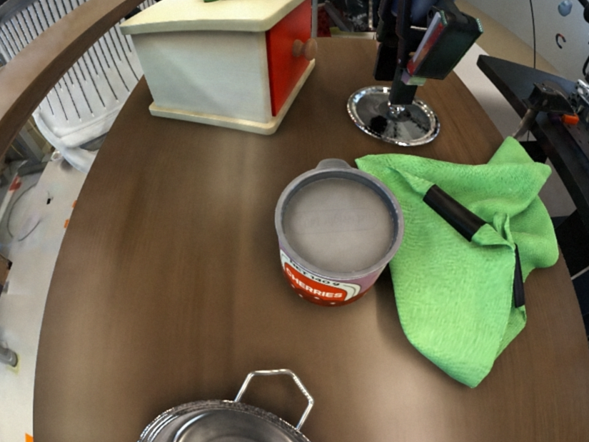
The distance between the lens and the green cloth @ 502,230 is 15.2 cm.
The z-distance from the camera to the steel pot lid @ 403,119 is 25.4 cm.
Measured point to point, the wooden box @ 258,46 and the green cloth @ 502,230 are 21.1 cm apart.
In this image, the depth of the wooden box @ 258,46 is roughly 17.7 cm.
